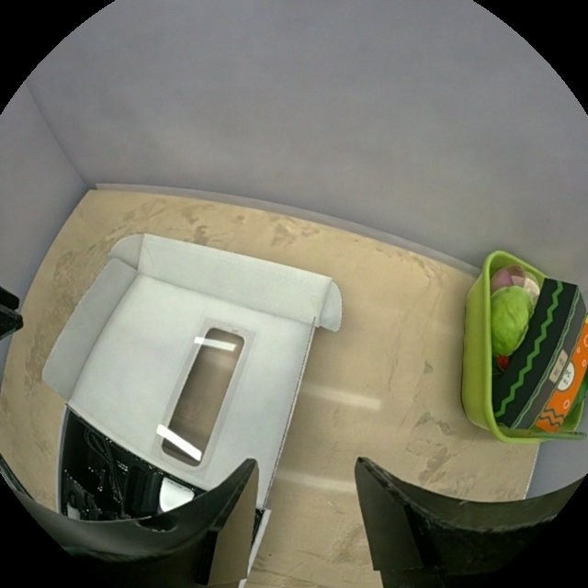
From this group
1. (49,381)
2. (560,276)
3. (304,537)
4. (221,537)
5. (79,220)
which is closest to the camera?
(221,537)

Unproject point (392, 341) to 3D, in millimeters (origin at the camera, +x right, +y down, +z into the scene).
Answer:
(130, 62, 289)

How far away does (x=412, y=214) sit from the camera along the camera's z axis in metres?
0.298

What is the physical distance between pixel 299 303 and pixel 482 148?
28.4cm

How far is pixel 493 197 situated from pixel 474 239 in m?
0.088

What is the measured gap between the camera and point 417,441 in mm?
237

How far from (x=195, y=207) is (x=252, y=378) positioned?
297 mm

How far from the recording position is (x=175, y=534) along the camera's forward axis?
2.6 centimetres

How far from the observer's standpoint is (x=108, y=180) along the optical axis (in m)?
0.379

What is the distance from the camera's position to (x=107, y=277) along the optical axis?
0.233 meters

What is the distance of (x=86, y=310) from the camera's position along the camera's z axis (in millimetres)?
207

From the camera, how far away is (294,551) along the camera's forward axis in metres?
0.173

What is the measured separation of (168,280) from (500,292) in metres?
0.445

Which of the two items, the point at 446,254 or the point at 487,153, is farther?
the point at 446,254

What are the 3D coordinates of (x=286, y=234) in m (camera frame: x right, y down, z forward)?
(-0.012, -0.088, 0.345)

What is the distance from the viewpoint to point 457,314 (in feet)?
1.008

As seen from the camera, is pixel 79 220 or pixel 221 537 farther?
pixel 79 220
